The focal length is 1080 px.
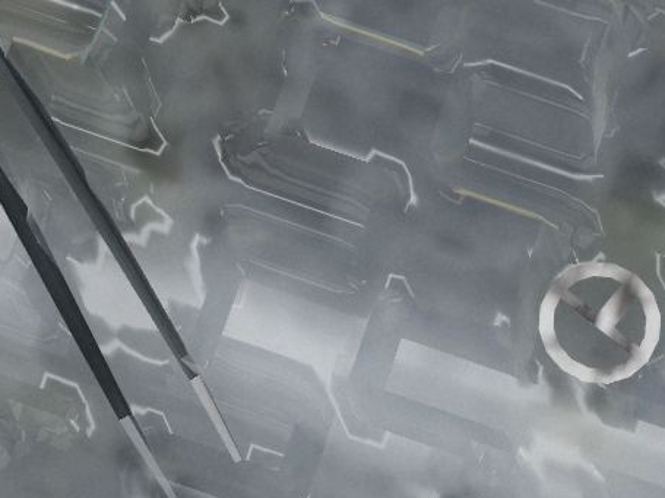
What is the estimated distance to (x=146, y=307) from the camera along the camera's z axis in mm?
148

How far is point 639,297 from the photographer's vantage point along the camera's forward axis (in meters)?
0.151

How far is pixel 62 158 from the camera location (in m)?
0.149

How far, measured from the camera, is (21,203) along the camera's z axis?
0.152m

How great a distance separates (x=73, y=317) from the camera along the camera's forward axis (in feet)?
0.485

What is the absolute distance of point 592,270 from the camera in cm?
15.2

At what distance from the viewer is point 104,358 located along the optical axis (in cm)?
15.2
